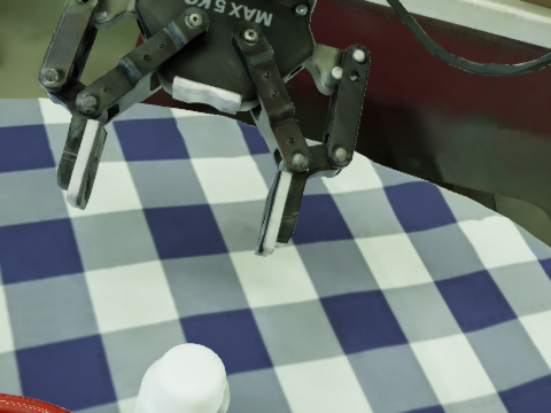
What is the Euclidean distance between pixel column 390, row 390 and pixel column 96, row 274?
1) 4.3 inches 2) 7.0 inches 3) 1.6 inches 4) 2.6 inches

2

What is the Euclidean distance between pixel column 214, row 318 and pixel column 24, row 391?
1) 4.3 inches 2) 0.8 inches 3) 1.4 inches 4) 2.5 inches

1

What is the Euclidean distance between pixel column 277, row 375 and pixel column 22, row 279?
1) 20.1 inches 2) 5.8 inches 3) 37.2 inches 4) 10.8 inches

2

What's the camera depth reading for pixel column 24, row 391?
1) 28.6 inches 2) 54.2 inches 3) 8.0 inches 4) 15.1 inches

4

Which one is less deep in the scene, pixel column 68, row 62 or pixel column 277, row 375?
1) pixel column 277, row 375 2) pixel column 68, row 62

2

